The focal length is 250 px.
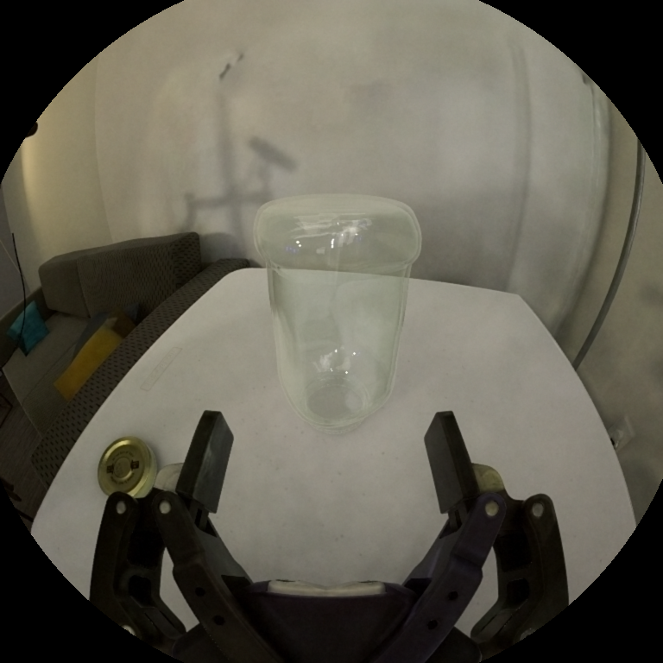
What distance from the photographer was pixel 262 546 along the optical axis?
0.118m

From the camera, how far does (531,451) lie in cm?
16.0

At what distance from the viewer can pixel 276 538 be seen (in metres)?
0.124

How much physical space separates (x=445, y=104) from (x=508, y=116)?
16.4 cm

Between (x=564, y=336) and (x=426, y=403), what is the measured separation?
0.818 meters

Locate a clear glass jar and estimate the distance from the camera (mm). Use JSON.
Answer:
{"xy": [324, 296], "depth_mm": 104}

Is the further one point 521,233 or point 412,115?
point 521,233

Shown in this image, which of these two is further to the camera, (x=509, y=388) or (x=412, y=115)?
(x=412, y=115)

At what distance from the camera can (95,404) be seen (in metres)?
0.256

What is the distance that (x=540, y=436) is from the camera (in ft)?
0.557

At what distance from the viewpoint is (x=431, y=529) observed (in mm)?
125

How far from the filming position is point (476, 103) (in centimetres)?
33.6

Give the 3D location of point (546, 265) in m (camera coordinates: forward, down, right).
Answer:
(0.522, -0.194, 0.631)

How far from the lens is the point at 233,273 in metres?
0.469

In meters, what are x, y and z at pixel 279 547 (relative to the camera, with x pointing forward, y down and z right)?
(0.119, 0.143, -0.034)

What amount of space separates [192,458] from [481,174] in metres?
0.700

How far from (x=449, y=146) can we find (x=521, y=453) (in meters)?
0.613

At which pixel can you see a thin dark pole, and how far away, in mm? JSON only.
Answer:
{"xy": [604, 306], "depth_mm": 242}

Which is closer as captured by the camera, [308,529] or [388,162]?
[308,529]
